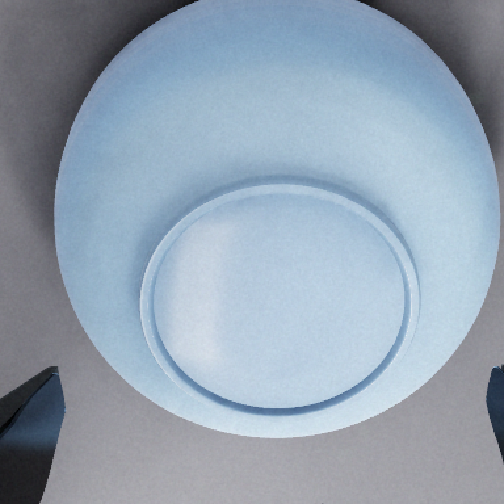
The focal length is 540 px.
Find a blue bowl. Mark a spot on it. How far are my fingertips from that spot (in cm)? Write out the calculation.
Where the fingertips would meet: pixel (276, 385), depth ≈ 10.6 cm
Blue bowl: pixel (293, 158), depth ≈ 11.2 cm
Forward = object depth - fingertip depth = 11.2 - 10.6 = 0.6 cm
Right of the fingertips ≈ 0.4 cm
Down from the fingertips ≈ -4.5 cm
Straight-line distance = sqrt(forward^2 + right^2 + down^2) = sqrt(0.6^2 + 0.4^2 + (-4.5)^2) = 4.6 cm
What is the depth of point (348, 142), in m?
0.112
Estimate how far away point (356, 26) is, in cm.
12.6
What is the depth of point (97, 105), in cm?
13.2
